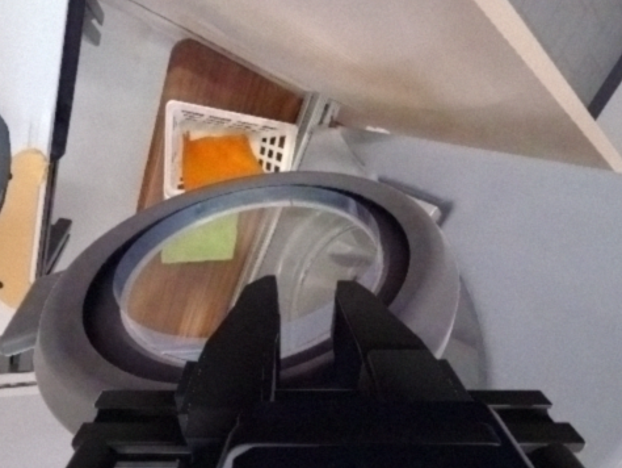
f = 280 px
### Could you estimate how far the point at column 570, row 201 is from the camera? No need to be exact.
16 centimeters

### i need the depth for the white basket at column 175, row 112
No need to be exact.
27 centimeters

### Distance of the point at column 509, row 161 from the lens? No need to be exact.
18 centimeters

### What's the depth to the point at column 566, row 197? No need to be exact.
16 centimeters

### the point at column 440, row 145 vs the point at column 96, row 363, which is further away
The point at column 440, row 145

### From the camera's point of view, is the point at column 358, row 418 or the point at column 62, row 137 farther away?
The point at column 62, row 137

### How far are the point at column 62, row 137 and the white basket at column 175, row 112 from each other? No need to be exact.
10 centimeters

